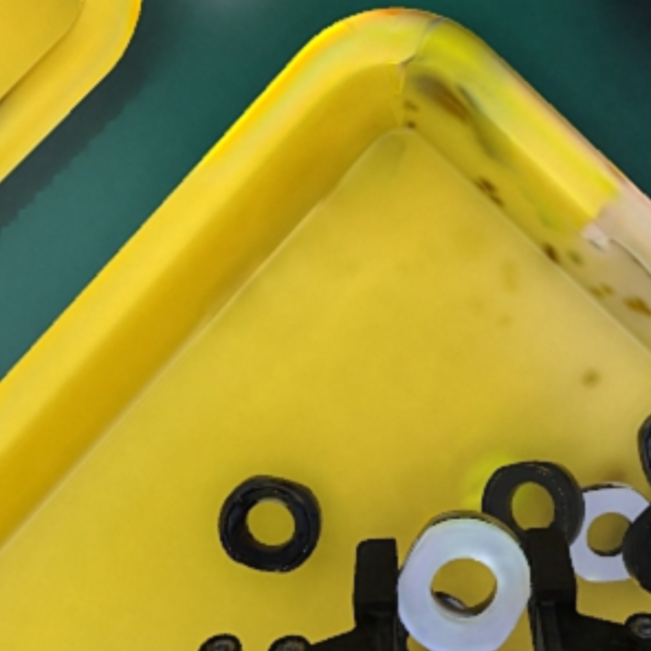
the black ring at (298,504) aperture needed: 1.1 inches
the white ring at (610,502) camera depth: 9.5 inches
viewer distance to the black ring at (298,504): 9.5 inches
